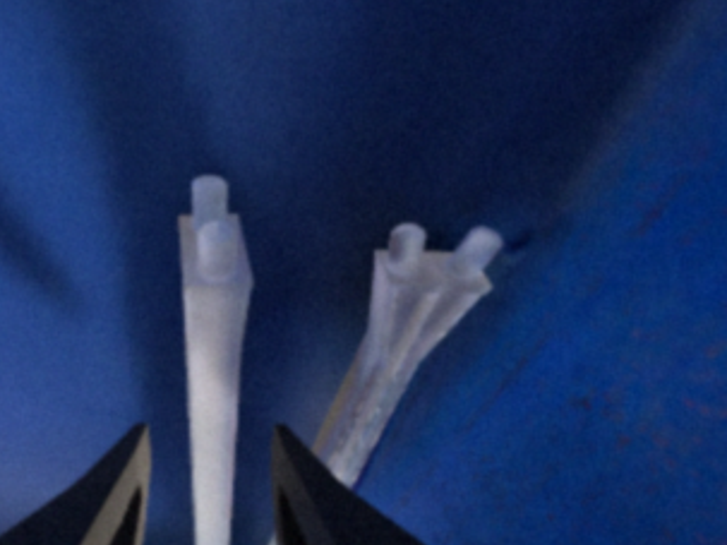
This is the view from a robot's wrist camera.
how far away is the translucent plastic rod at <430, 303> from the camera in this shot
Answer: The estimated depth of the translucent plastic rod at <430, 303> from the camera is 3.8 inches.
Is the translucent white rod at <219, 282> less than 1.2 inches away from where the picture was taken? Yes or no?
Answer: no
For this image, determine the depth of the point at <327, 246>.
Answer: The camera is separated from the point at <327, 246> by 3.8 inches.
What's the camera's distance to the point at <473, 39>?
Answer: Relative to the camera, the point at <473, 39> sits at a depth of 3.2 inches.
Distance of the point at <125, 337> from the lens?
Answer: The picture puts the point at <125, 337> at a depth of 3.7 inches.
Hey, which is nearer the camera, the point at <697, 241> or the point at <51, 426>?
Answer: When the point at <697, 241> and the point at <51, 426> are compared by distance to the camera, the closer is the point at <697, 241>.
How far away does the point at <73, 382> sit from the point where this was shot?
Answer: The range from the camera to the point at <73, 382> is 3.9 inches.
